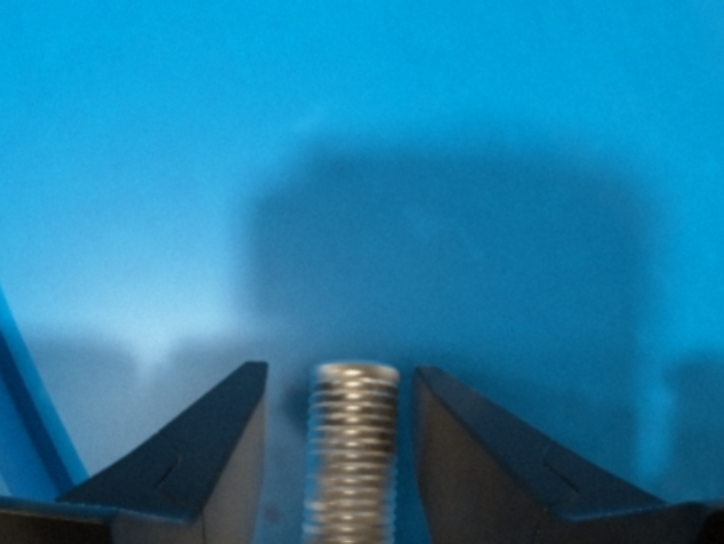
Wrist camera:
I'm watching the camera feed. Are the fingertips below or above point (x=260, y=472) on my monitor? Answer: Above
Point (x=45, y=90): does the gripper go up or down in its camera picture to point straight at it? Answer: Up
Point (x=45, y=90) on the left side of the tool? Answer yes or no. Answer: Yes
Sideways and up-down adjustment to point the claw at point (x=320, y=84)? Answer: 3 millimeters left; 52 millimeters up
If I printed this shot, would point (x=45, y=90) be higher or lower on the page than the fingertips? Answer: Higher
